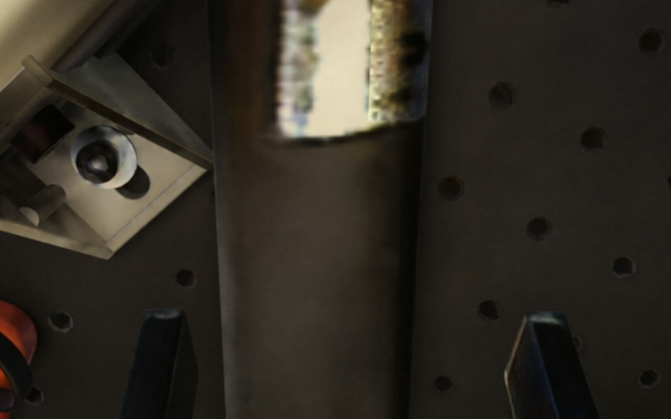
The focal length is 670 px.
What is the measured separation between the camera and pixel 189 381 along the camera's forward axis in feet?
0.406

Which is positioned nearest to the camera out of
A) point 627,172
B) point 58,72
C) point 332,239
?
point 58,72

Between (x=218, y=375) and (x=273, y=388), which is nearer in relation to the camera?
(x=273, y=388)

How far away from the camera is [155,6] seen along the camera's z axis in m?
0.143

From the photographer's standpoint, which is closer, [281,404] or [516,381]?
[516,381]

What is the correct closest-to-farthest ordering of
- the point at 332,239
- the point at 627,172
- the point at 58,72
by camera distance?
1. the point at 58,72
2. the point at 332,239
3. the point at 627,172

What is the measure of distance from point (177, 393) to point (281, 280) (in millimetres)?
36

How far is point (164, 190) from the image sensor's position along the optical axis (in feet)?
0.521

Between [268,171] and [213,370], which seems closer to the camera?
[268,171]

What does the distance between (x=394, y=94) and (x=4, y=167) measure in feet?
0.294

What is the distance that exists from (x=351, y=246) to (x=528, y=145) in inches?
2.15

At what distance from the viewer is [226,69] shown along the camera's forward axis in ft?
0.420

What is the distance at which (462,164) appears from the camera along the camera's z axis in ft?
0.539

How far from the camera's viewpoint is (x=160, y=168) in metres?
0.158

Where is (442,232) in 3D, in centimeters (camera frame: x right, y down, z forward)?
(2.7, 0.6, 17.0)

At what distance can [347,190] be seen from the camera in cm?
13.6

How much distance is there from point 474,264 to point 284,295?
5.6 cm

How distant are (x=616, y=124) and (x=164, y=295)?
0.396 ft

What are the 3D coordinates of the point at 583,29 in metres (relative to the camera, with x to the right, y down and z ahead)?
(0.057, -0.041, 0.154)

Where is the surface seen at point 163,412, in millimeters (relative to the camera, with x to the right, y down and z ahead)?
(-27, 32, 104)

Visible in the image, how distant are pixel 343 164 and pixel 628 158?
77 millimetres

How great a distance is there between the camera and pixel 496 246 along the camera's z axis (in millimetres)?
172

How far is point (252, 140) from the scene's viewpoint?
0.132m
